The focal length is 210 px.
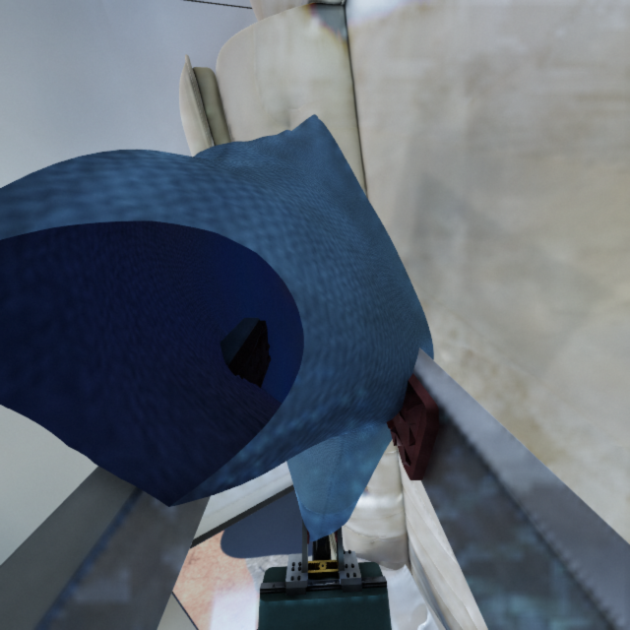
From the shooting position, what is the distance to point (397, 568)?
1171 mm

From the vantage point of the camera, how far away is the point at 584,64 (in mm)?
219

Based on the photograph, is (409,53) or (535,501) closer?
(535,501)

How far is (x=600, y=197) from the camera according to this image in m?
0.23

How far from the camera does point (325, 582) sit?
0.26 m

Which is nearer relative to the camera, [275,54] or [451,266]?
[451,266]

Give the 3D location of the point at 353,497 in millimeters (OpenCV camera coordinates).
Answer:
(43, 200, 230)

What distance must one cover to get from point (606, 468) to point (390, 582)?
1194 mm

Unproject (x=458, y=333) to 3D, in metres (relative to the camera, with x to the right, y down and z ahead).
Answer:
(0.305, 0.039, 0.447)

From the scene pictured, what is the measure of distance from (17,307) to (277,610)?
40.5 centimetres

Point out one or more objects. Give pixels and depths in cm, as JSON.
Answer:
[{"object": "blue cushion", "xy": [126, 377], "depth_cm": 1.7}]

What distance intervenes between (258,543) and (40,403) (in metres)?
1.87

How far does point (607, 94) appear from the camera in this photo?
0.21 meters

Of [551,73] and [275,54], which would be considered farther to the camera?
[275,54]

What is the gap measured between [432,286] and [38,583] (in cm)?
53.7

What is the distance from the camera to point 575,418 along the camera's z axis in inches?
12.16

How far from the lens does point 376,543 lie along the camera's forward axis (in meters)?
1.11

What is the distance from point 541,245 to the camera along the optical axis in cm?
28.7
